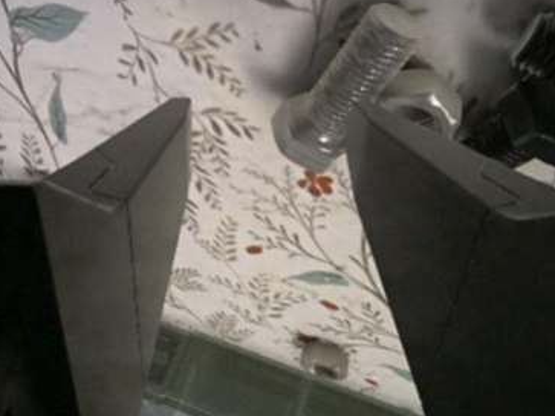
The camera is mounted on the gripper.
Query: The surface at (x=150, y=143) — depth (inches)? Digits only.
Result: 3.1
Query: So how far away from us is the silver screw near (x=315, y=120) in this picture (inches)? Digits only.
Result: 5.9
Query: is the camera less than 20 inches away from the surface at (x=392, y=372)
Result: yes
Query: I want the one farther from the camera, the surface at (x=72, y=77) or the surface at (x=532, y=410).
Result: surface at (x=72, y=77)
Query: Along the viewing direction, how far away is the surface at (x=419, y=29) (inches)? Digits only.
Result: 5.1
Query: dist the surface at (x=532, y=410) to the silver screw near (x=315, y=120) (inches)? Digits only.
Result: 3.9
